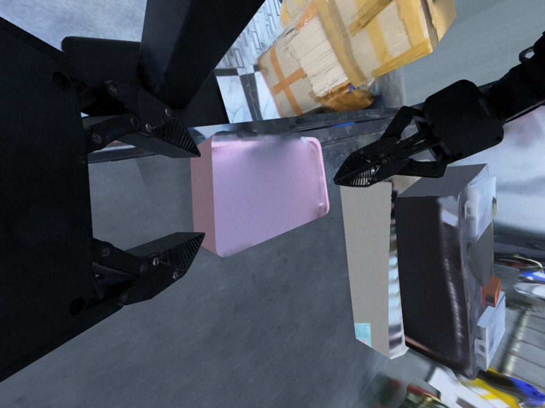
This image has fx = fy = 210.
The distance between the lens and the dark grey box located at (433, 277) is 13.6 in.
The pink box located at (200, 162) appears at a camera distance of 8.7 in.
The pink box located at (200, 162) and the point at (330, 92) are 44.1 in apart.
